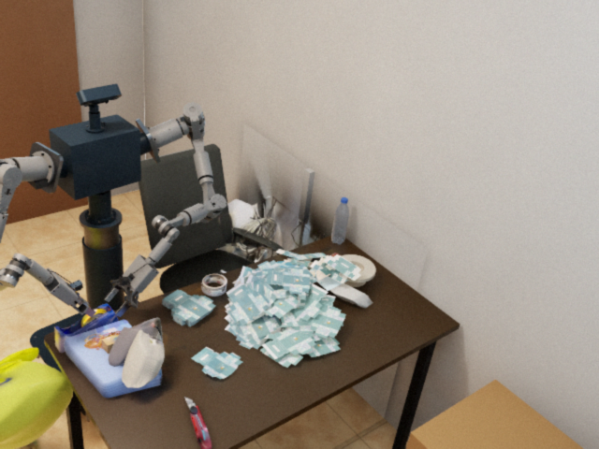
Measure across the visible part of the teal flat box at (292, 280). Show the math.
Physical size ≈ 16.2 cm
Opposite edges: (266, 280), (309, 280)
Apparent size = 309 - 266 = 43 px
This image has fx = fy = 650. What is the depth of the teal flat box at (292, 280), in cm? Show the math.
Depth = focal length × physical size / apparent size = 650 × 16.2 / 43 = 244.9 cm
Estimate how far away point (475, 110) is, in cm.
219.7
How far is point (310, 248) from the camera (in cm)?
281.2
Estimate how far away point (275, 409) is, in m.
2.032
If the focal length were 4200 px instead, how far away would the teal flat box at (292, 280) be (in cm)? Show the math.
Depth = focal length × physical size / apparent size = 4200 × 16.2 / 43 = 1582.3 cm
